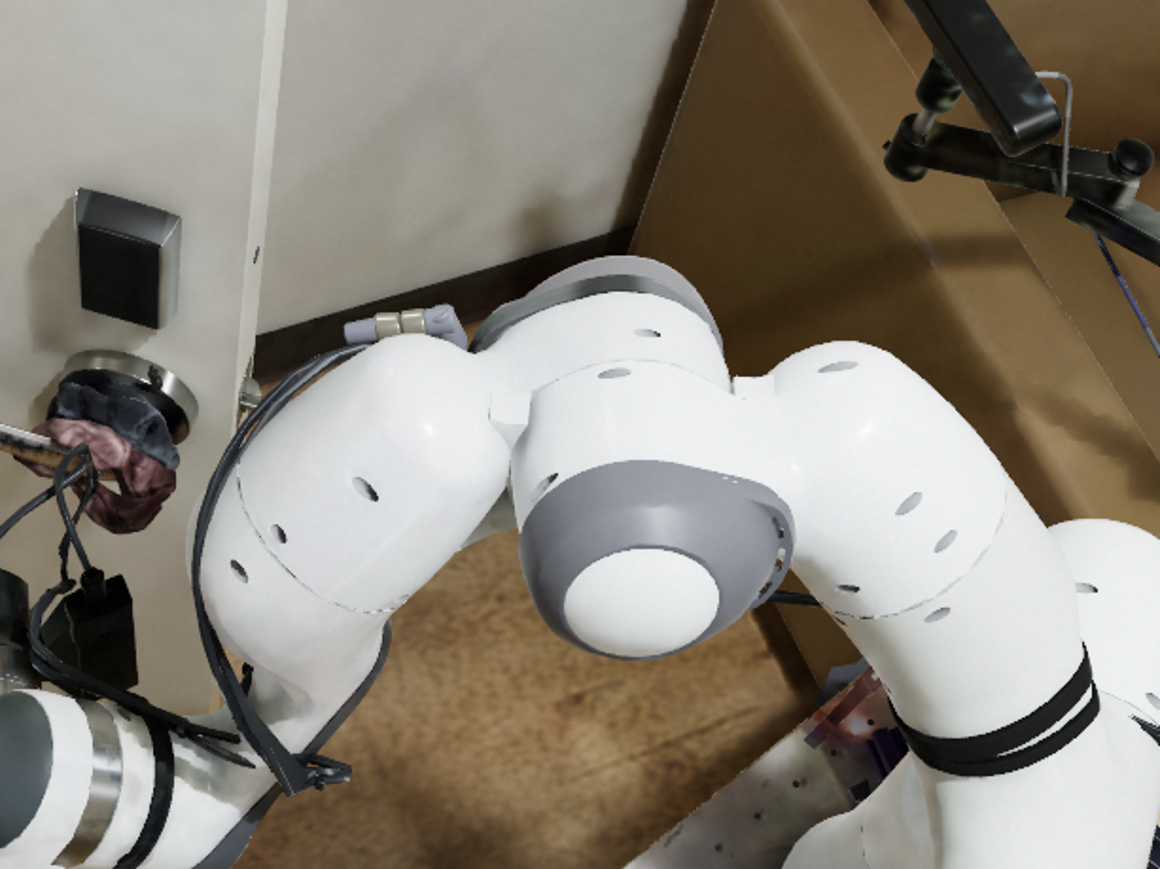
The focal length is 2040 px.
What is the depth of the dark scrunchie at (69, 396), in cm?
127.3
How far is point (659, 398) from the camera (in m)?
0.91
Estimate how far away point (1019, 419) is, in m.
1.74
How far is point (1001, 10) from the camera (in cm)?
199.4
